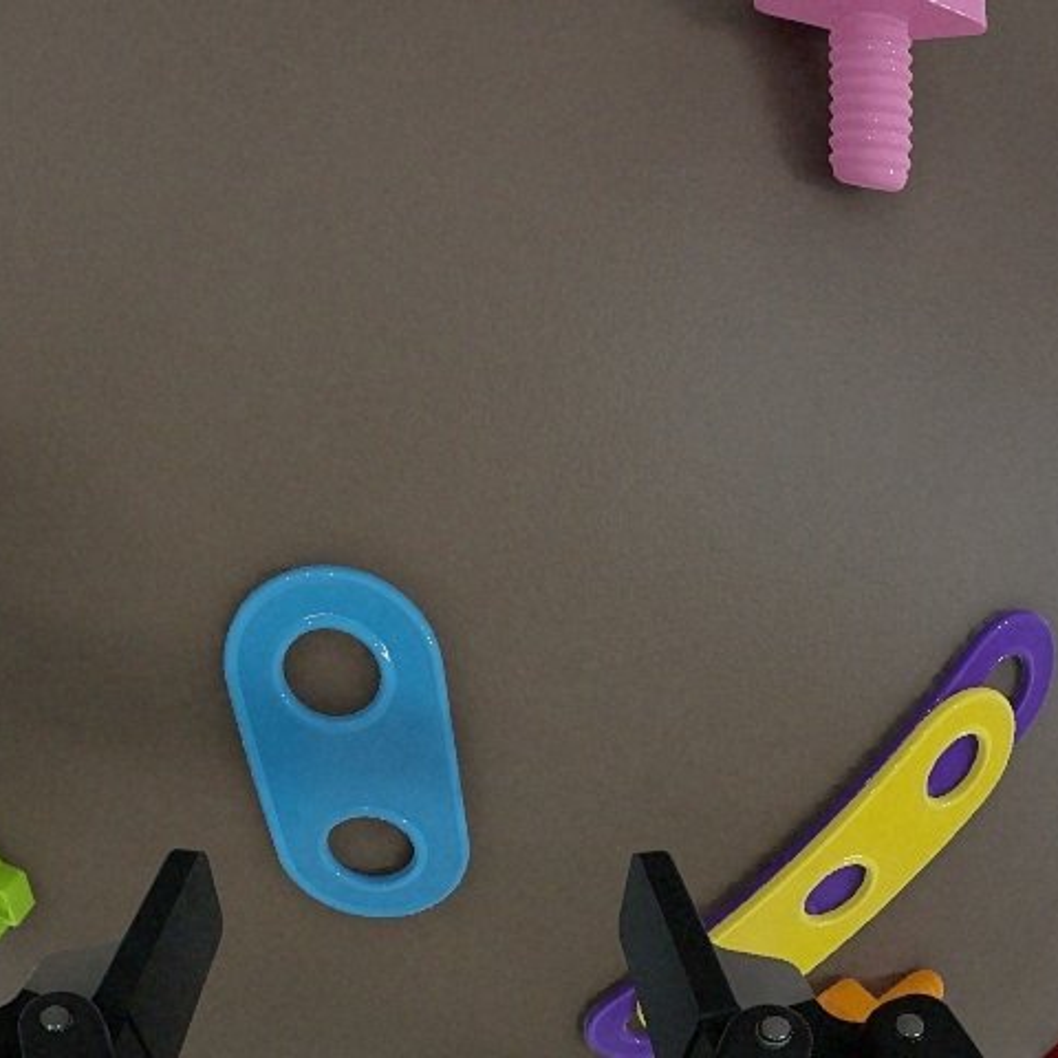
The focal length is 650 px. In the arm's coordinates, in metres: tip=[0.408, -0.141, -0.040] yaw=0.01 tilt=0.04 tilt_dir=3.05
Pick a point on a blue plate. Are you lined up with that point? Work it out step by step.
Blue plate: pixel (281, 741)
Where the gripper would land: (429, 760)
Offset right in the image ≈ -0.036 m
Offset up in the image ≈ 0.003 m
Image right, in the arm's axes = (cos(yaw), sin(yaw)) = (cos(0.01), sin(0.01)) = (1.000, 0.010)
Image up, in the arm's axes = (-sin(yaw), cos(yaw)) = (-0.010, 1.000)
Move = offset right × image right + offset up × image up = -0.036 × (1.000, 0.010) + 0.003 × (-0.010, 1.000) = (-0.036, 0.003) m
Goal = tip + move = (0.408, -0.141) + (-0.036, 0.003) = (0.372, -0.138) m
Length of the move = √((-0.036)² + 0.003²) = 0.036 m
Lined up (within 0.02 m)? 0.036 ≥ 0.02, so no
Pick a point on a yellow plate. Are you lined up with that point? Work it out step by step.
Yellow plate: pixel (898, 840)
Where the gripper would land: (429, 760)
Offset right in the image ≈ 0.143 m
Offset up in the image ≈ -0.038 m
Image right, in the arm's axes = (cos(yaw), sin(yaw)) = (cos(0.01), sin(0.01)) = (1.000, 0.010)
Image up, in the arm's axes = (-sin(yaw), cos(yaw)) = (-0.010, 1.000)
Move = offset right × image right + offset up × image up = 0.143 × (1.000, 0.010) + (-0.038) × (-0.010, 1.000) = (0.143, -0.037) m
Goal = tip + move = (0.408, -0.141) + (0.143, -0.037) = (0.551, -0.178) m
Length of the move = √(0.143² + (-0.037)²) = 0.148 m
Lined up (within 0.02 m)? 0.148 ≥ 0.02, so no
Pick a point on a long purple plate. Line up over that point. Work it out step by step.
Long purple plate: pixel (1032, 646)
Where the gripper would land: (429, 760)
Offset right in the image ≈ 0.184 m
Offset up in the image ≈ 0.021 m
Image right, in the arm's axes = (cos(yaw), sin(yaw)) = (cos(0.01), sin(0.01)) = (1.000, 0.010)
Image up, in the arm's axes = (-sin(yaw), cos(yaw)) = (-0.010, 1.000)
Move = offset right × image right + offset up × image up = 0.184 × (1.000, 0.010) + 0.021 × (-0.010, 1.000) = (0.184, 0.023) m
Goal = tip + move = (0.408, -0.141) + (0.184, 0.023) = (0.592, -0.118) m
Length of the move = √(0.184² + 0.023²) = 0.185 m
Lined up before the move (within 0.02 m)? 0.185 ≥ 0.02, so no
